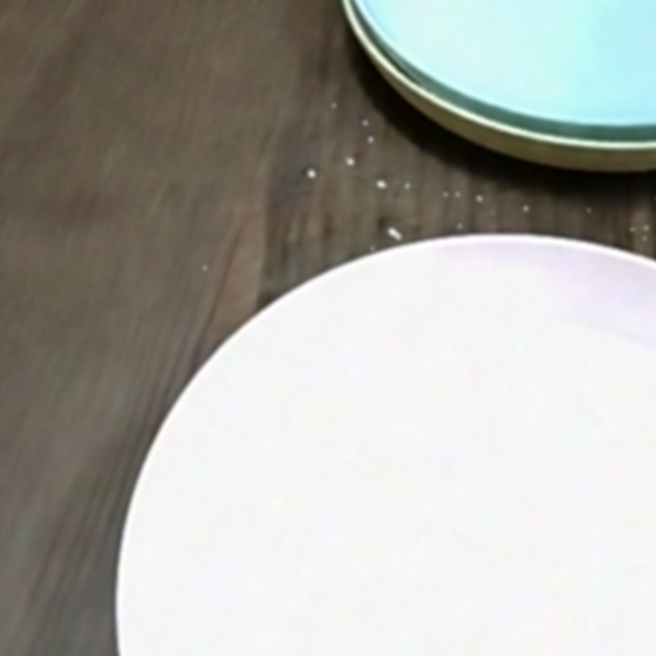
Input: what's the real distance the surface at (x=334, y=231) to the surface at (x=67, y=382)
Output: roughly 9.2 cm
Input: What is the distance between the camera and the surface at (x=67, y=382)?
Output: roughly 32.9 cm
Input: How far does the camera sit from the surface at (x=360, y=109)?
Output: roughly 39.1 cm
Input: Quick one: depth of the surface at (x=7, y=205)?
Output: roughly 37.5 cm
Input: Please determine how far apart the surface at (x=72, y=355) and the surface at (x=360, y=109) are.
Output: roughly 13.0 cm
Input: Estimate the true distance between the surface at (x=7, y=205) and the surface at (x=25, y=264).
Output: roughly 2.8 cm
